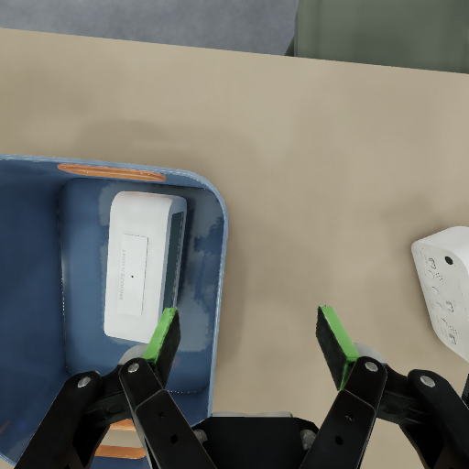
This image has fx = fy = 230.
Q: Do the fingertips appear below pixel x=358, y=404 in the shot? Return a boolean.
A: False.
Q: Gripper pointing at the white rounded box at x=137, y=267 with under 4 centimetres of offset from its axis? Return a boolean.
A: false
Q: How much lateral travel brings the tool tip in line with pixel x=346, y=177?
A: Around 0.113 metres to the right.
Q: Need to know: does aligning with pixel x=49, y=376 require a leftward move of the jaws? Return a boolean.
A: true
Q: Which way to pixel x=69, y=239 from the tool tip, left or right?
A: Left, judging by the image.
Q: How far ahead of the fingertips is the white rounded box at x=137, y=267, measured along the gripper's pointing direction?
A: About 0.035 metres.
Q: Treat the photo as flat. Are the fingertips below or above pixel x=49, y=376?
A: In the photo, the fingertips are above pixel x=49, y=376.
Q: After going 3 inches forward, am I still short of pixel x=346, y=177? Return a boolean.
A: true
